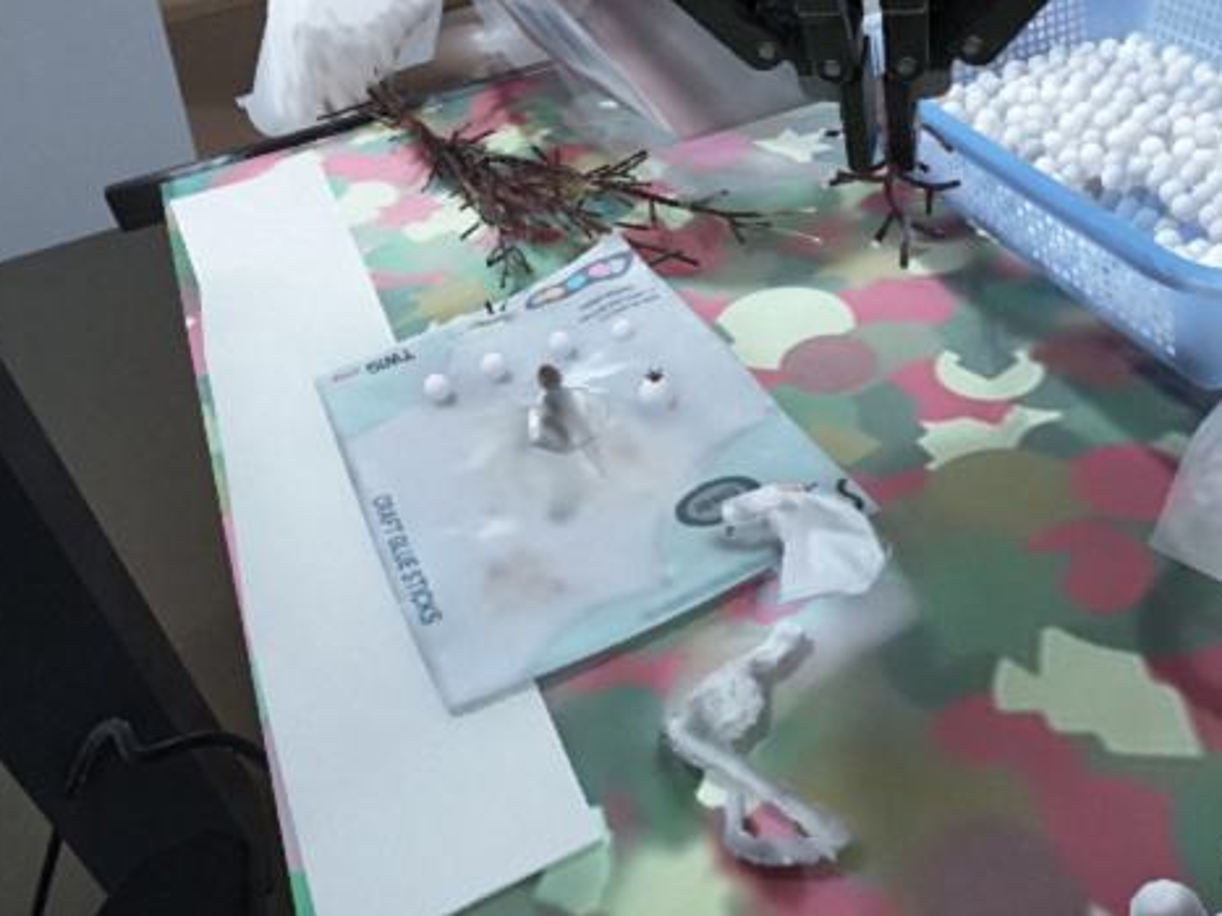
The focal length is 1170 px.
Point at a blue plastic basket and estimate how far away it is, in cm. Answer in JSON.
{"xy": [1207, 328], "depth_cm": 38.4}
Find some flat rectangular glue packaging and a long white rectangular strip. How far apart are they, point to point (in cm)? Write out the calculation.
Flat rectangular glue packaging: pixel (485, 577), depth ≈ 37.0 cm
Long white rectangular strip: pixel (427, 823), depth ≈ 30.9 cm
Offset across the image ≈ 5.3 cm
Depth offset = 37.0 − 30.9 = 6.1 cm
Distance = √(offset across the image² + depth offset²) = √(5.3² + 6.1²) = 8.1 cm
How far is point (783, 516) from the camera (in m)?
0.37
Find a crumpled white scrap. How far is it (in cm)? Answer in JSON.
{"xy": [710, 731], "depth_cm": 31.5}
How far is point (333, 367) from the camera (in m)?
0.49
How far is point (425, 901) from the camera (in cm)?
29.1
